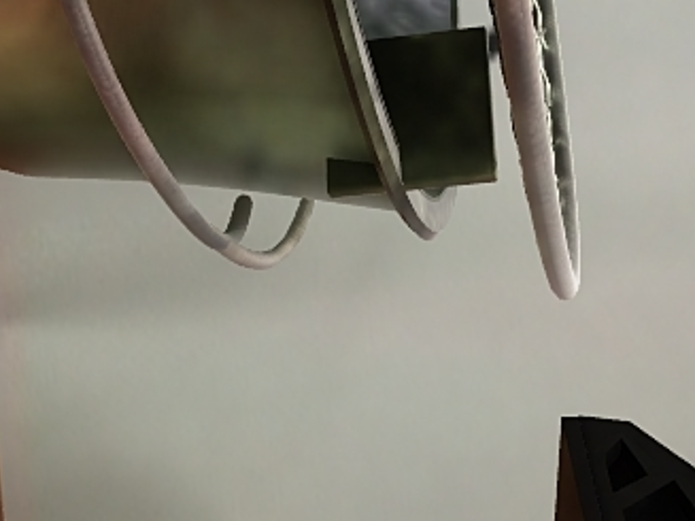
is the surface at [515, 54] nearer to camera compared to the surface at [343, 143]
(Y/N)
Y
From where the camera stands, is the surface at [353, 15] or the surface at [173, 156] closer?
the surface at [353, 15]
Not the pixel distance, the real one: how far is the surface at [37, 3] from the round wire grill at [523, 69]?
7.2 cm
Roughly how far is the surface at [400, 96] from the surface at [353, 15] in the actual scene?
3.6 cm
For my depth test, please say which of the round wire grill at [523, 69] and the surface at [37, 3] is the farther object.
the surface at [37, 3]
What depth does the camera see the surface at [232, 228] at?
25.0 cm
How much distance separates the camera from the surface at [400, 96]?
23.5 cm
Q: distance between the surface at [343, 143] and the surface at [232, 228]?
3.1 cm
